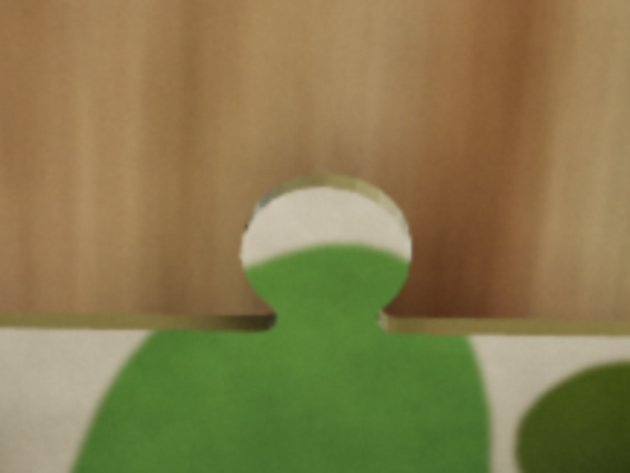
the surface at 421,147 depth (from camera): 15.3 cm.
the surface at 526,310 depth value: 15.9 cm.
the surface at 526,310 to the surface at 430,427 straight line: 4.1 cm.
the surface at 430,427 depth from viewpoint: 12.1 cm.
